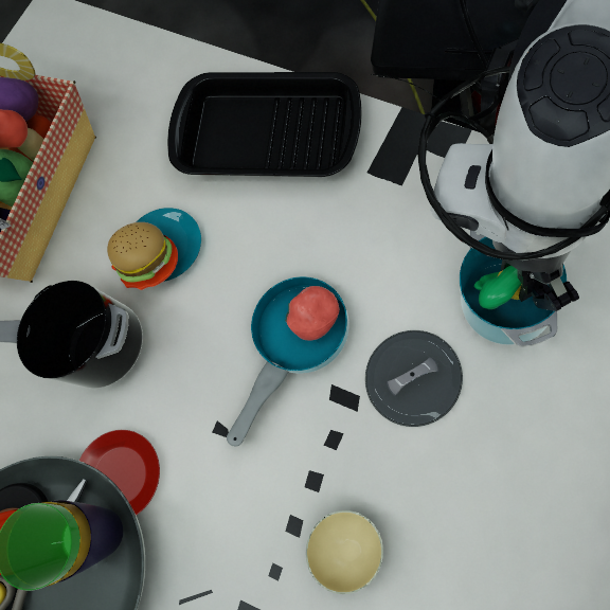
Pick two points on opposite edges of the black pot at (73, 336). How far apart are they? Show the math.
Actual size ≈ 13.4 cm
Opposite edges: (26, 309), (131, 369)
Size in pixels = √((131 − 26)² + (369 − 309)²) = 121 px
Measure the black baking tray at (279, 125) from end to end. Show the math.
Actual size ≈ 25.7 cm
Opposite edges: (169, 124), (361, 124)
Size in pixels = 361 − 169 = 192 px
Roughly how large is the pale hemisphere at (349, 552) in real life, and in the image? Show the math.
Actual size ≈ 7.9 cm
Opposite edges: (306, 552), (383, 552)
Size in pixels = 383 − 306 = 77 px
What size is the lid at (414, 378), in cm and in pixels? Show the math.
Actual size ≈ 11.1 cm
Opposite edges: (365, 378), (462, 378)
Size in pixels = 462 − 365 = 97 px
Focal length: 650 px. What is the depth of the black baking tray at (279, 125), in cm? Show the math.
Depth = focal length × actual size ÷ size in pixels = 650 × 25.7 ÷ 192 = 87.0 cm
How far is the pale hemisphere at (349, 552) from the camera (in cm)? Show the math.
Depth = focal length × actual size ÷ size in pixels = 650 × 7.9 ÷ 77 = 66.7 cm
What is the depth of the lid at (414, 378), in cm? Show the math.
Depth = focal length × actual size ÷ size in pixels = 650 × 11.1 ÷ 97 = 74.4 cm
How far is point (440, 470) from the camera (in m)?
0.712
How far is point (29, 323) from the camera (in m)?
0.742
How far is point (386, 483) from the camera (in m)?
0.714
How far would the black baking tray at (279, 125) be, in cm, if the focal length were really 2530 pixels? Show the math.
Depth = focal length × actual size ÷ size in pixels = 2530 × 25.7 ÷ 192 = 338.7 cm
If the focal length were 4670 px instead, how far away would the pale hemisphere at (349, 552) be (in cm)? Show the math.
Depth = focal length × actual size ÷ size in pixels = 4670 × 7.9 ÷ 77 = 479.1 cm
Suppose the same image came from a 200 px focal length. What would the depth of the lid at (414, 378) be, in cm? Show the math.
Depth = focal length × actual size ÷ size in pixels = 200 × 11.1 ÷ 97 = 22.9 cm
